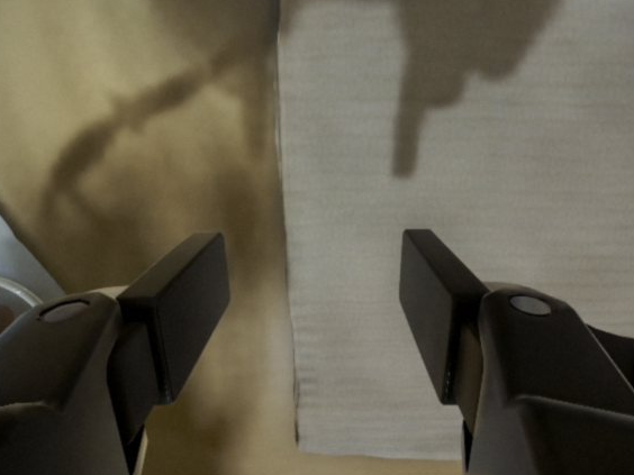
The spot at pixel (44,153) lies at roughly 128 mm from the camera.
The z-distance from the camera to the spot at pixel (482,191) is 120 mm.
From the viewpoint of this photo, the spot at pixel (168,472) is 178 mm away.
The camera sees the spot at pixel (456,60) at a depth of 106 mm.
The image puts the spot at pixel (16,161) at a depth of 129 mm.
The distance from the camera to the spot at pixel (400,1) is 101 mm.
